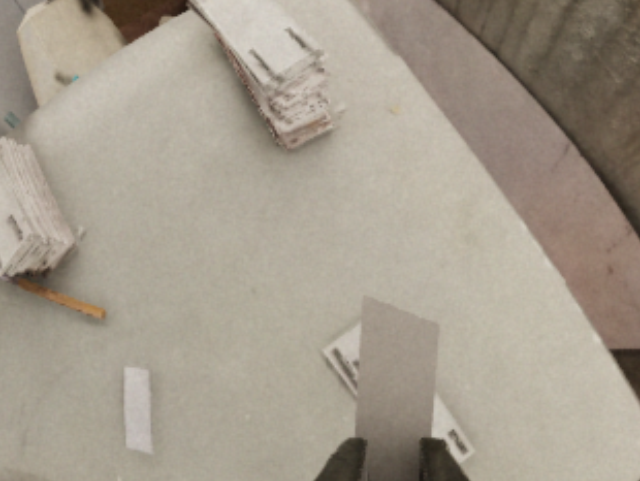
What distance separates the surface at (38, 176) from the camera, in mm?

Estimated at 206 millimeters.

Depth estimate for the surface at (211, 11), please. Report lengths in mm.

Somewhere near 160 millimeters.

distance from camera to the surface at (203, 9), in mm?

It's about 161 millimeters away.

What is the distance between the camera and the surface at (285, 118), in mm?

It's roughly 183 millimeters from the lens.

